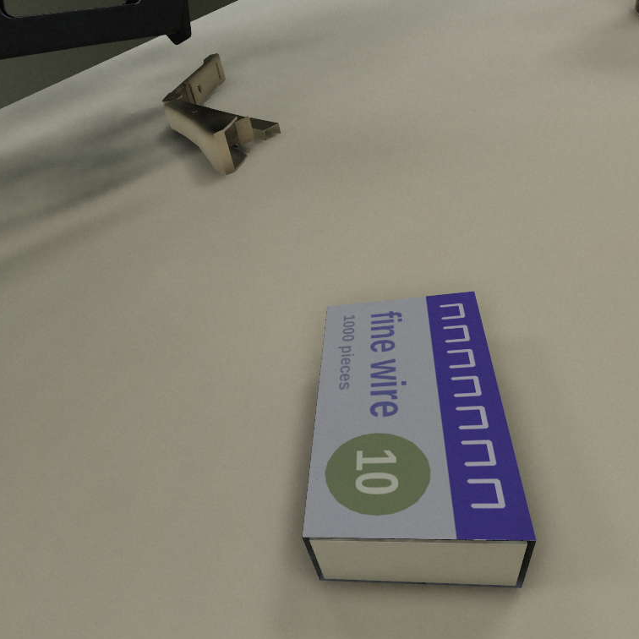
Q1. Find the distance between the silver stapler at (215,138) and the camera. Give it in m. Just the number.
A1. 0.204

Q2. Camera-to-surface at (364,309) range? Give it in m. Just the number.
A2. 0.095

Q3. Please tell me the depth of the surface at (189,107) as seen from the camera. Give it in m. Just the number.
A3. 0.254

